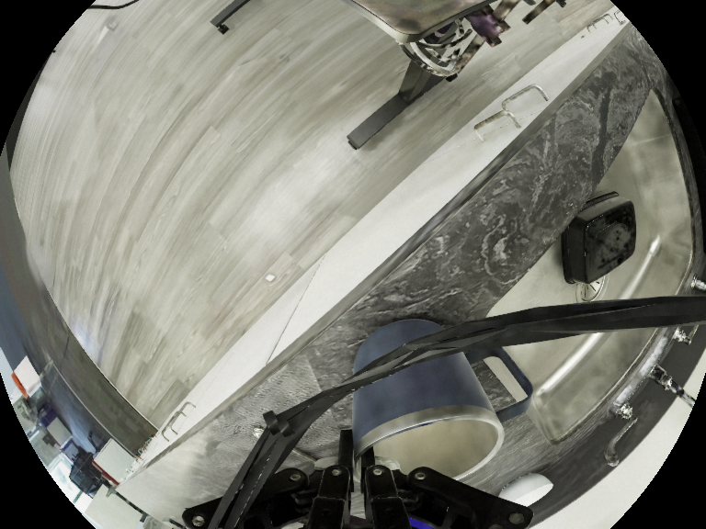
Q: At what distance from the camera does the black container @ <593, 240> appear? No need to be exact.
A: About 0.27 m.
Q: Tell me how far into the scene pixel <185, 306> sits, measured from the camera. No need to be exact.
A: About 1.16 m.
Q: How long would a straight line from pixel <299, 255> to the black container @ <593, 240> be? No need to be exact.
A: About 1.01 m.
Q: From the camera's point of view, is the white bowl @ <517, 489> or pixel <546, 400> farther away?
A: Pixel <546, 400>.
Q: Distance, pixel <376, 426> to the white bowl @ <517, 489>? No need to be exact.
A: About 0.45 m.
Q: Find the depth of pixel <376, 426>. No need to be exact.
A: About 0.11 m.
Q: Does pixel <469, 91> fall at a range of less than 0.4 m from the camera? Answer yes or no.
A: No.
